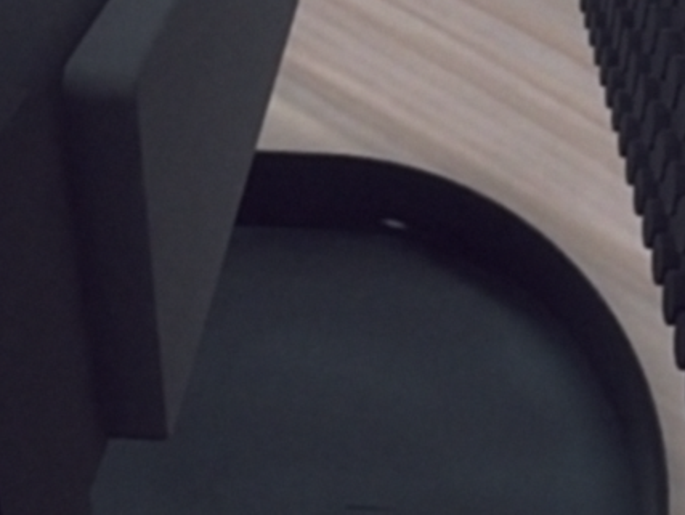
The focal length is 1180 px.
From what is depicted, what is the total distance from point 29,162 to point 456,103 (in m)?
0.292

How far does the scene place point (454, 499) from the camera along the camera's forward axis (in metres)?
0.277

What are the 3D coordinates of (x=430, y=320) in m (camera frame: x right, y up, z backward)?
(0.022, -0.016, -0.299)

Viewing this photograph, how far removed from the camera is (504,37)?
0.341m

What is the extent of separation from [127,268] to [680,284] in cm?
3.0

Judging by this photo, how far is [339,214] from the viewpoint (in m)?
0.305

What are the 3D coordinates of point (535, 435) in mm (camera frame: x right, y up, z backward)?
(47, -43, -284)

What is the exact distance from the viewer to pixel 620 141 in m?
0.083

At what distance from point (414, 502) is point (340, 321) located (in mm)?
50

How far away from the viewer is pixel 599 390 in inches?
11.37

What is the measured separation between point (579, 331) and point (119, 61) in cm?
24.6

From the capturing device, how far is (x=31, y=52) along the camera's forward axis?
0.158 ft

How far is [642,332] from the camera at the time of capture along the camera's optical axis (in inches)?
11.69

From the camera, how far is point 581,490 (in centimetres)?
27.7

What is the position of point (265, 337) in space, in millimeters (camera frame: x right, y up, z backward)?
(-19, -20, -298)

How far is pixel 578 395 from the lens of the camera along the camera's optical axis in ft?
0.946
